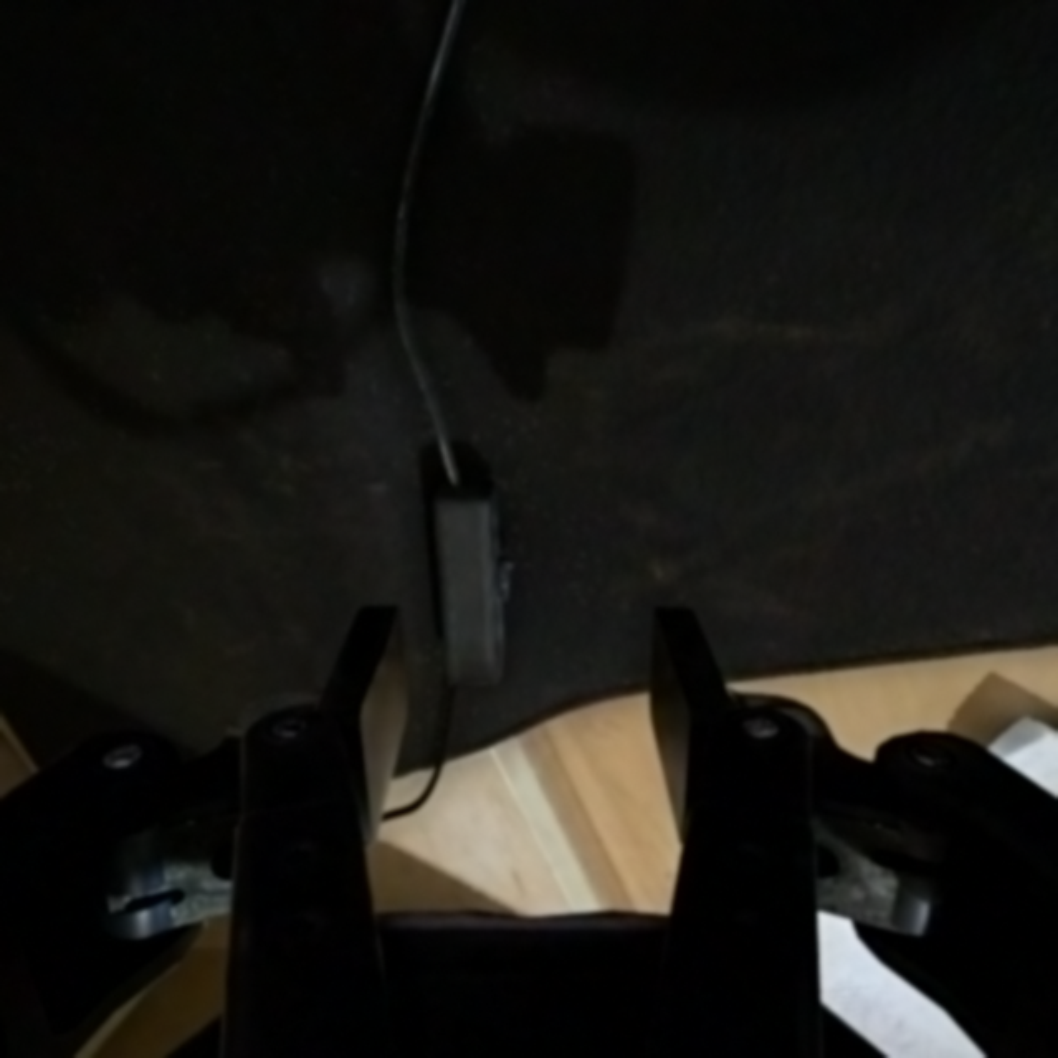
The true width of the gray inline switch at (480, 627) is 18 mm.
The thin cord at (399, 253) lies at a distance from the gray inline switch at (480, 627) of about 100 mm.
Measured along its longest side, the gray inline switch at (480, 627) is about 57 mm.
